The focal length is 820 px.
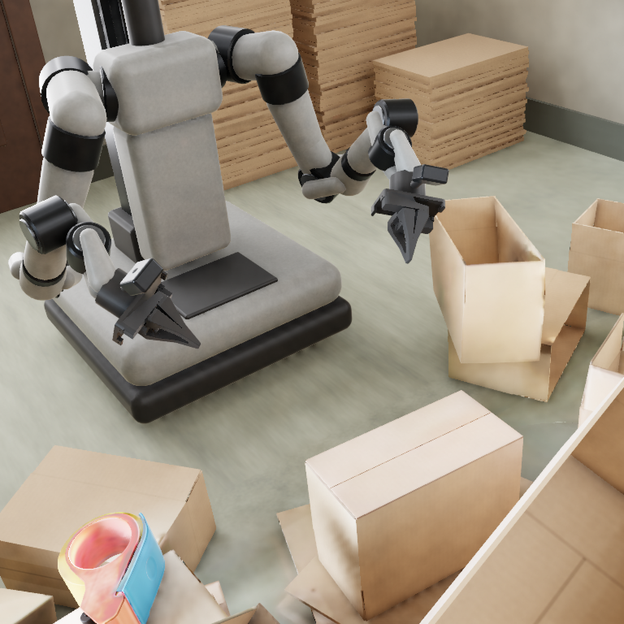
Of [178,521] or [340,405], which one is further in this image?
[340,405]

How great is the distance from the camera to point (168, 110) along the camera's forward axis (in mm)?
1385

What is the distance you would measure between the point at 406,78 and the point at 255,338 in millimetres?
1092

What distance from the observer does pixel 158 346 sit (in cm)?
142.2

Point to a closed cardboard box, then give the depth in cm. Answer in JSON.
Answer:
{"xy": [418, 526], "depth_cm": 104.2}

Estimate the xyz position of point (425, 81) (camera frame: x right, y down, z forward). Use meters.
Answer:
(0.310, -0.630, 2.231)

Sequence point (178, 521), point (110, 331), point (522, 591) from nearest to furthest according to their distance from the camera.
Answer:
point (522, 591) → point (178, 521) → point (110, 331)

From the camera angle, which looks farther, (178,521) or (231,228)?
(231,228)

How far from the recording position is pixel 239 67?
1.437 metres

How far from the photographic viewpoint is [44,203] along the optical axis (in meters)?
1.081

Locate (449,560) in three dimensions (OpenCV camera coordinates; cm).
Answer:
(18.8, 33.9, 111.3)

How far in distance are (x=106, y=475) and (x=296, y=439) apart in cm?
36.3

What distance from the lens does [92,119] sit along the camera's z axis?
1236 millimetres

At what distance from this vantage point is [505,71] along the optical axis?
2.352 meters

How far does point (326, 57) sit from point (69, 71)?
1.228m

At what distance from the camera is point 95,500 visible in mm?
1185

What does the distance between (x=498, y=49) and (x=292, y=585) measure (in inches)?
69.94

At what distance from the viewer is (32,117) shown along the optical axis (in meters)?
2.340
